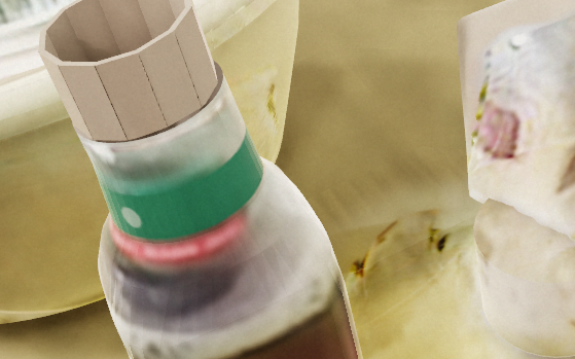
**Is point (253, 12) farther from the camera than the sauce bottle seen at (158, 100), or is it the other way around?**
That would be point (253, 12).

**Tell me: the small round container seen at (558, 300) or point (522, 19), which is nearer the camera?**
That would be the small round container seen at (558, 300).

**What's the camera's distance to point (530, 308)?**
It's roughly 32.0 cm from the lens.

